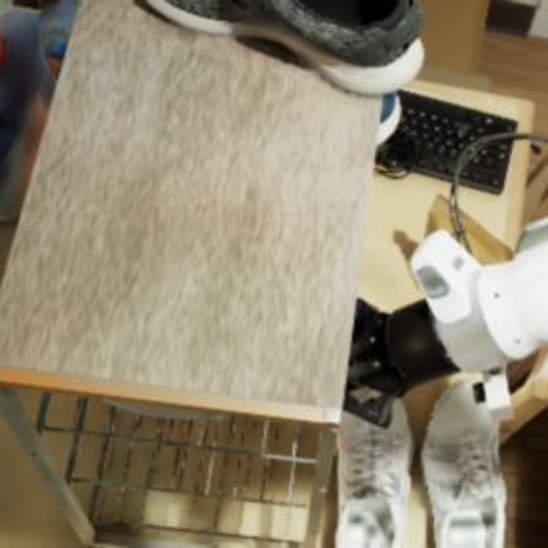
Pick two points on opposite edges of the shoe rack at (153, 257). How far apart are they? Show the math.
Real span ~ 29.9 cm
Edge pixels: (9, 252), (353, 319)
Span in pixels = sqrt((353 - 9)**2 + (319 - 252)**2) = 350 px
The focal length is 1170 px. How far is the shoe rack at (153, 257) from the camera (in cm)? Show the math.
Depth = focal length * real span / span in pixels = 1170 * 29.9 / 350 = 100.0 cm
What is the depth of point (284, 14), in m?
1.036
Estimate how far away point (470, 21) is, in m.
2.321
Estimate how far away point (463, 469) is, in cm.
154.3
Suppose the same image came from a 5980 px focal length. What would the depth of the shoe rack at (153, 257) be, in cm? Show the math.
Depth = focal length * real span / span in pixels = 5980 * 29.9 / 350 = 510.9 cm
